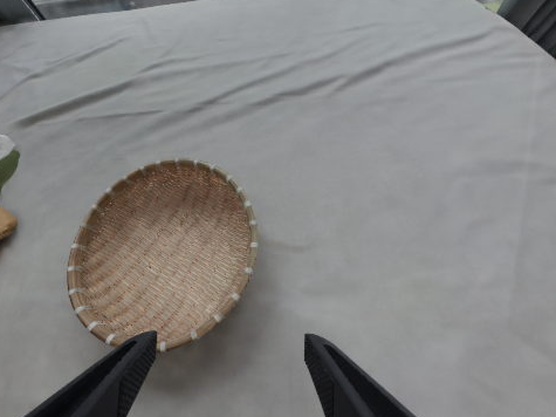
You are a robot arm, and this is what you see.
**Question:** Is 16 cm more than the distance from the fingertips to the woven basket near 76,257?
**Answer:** No

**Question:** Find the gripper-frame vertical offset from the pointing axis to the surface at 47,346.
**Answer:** The gripper's vertical error to the surface at 47,346, expressed in its own frame, is 0.170 m down.

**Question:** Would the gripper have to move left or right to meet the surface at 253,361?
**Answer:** I'd say right.

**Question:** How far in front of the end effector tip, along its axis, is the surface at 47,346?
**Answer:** 0.288 m in the pointing direction.

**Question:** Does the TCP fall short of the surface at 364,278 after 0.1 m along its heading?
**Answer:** Yes

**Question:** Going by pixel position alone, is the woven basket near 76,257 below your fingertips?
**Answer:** No.

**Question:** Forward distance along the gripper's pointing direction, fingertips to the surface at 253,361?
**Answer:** Estimated 0.238 m.

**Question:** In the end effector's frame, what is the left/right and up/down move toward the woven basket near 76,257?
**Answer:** The gripper should go 0.236 m left and 0.031 m down.

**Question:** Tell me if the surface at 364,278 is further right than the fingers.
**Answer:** Yes

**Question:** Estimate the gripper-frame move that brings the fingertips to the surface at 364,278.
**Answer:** Using the gripper's own axes, the move from the fingertips to the surface at 364,278 is 0.194 m right, 0.067 m down and 0.264 m forward.

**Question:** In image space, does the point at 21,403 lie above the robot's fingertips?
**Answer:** No.

